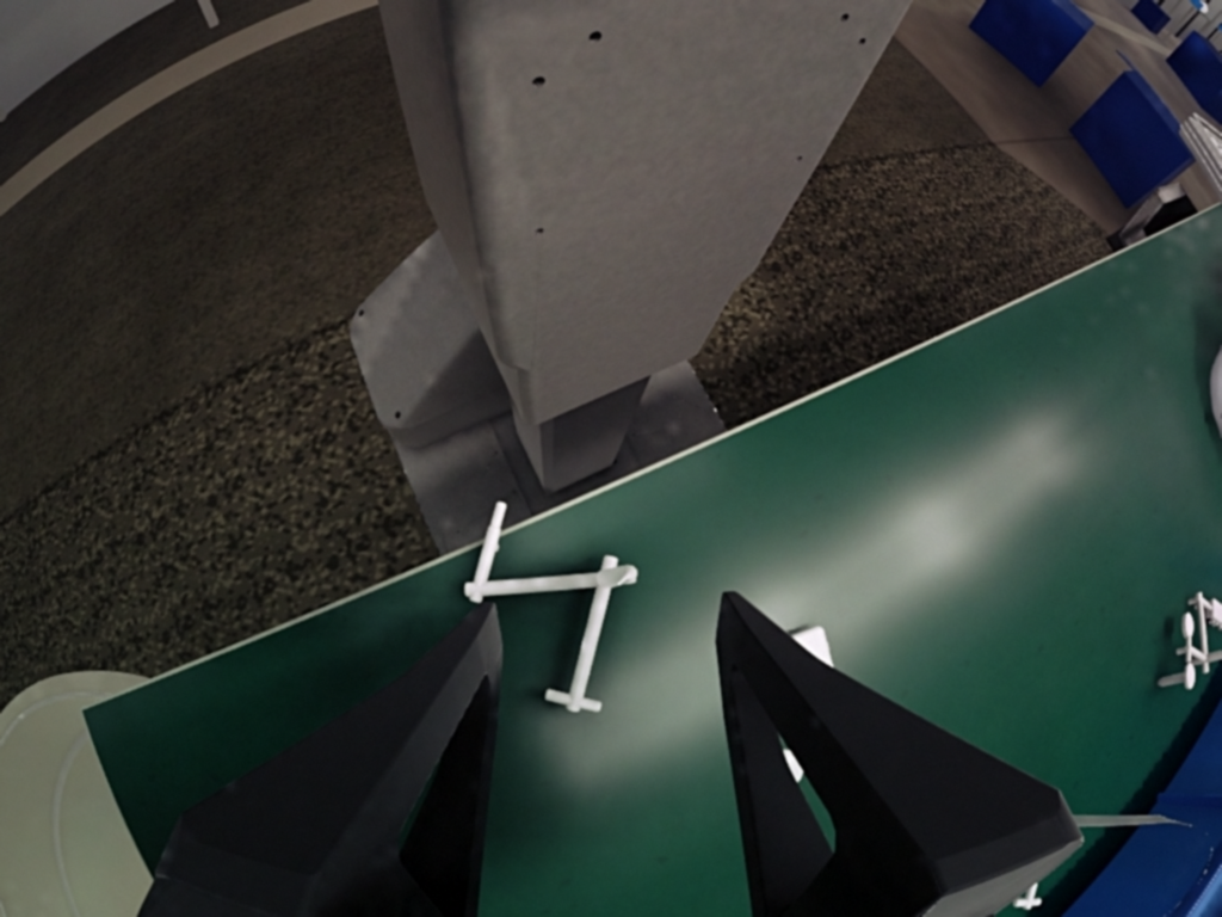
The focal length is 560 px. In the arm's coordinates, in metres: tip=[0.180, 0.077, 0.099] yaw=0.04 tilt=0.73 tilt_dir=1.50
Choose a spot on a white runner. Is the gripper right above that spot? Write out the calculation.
White runner: pixel (576, 702)
Going straight down, the gripper lands at: (587, 614)
Offset right in the image ≈ -0.004 m
Offset up in the image ≈ -0.027 m
Image right, in the arm's axes = (cos(yaw), sin(yaw)) = (cos(0.04), sin(0.04)) = (0.999, 0.040)
Image up, in the arm's axes = (-sin(yaw), cos(yaw)) = (-0.040, 0.999)
Move = offset right × image right + offset up × image up = -0.004 × (0.999, 0.040) + (-0.027) × (-0.040, 0.999) = (-0.003, -0.027) m
Goal = tip + move = (0.180, 0.077) + (-0.003, -0.027) = (0.177, 0.050) m
Length of the move = √((-0.003)² + (-0.027)²) = 0.027 m
Lined up (within 0.02 m)? 0.027 ≥ 0.02, so no
